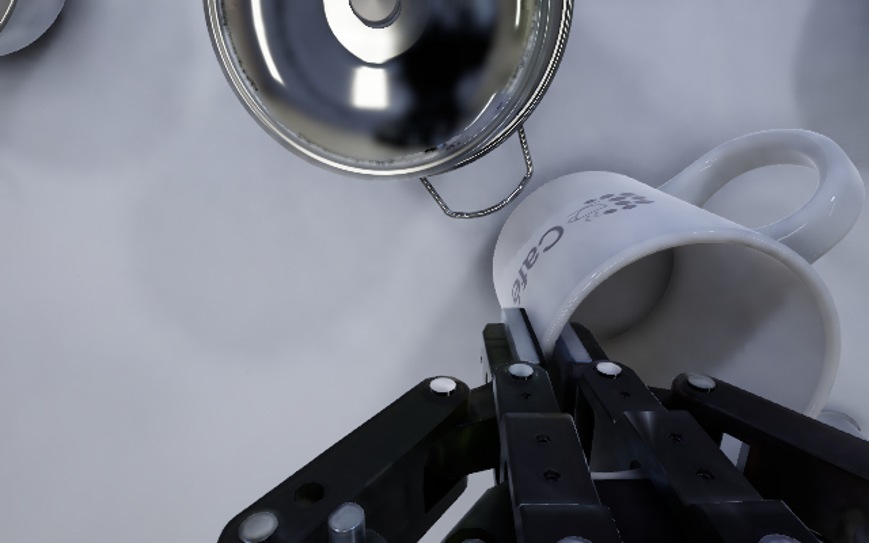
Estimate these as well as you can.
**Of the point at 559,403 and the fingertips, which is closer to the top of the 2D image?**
The fingertips are closer to the top edge than the point at 559,403.

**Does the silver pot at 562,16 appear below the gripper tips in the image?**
No.

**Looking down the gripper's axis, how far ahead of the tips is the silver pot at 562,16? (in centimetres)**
Looks like 1.1 cm.

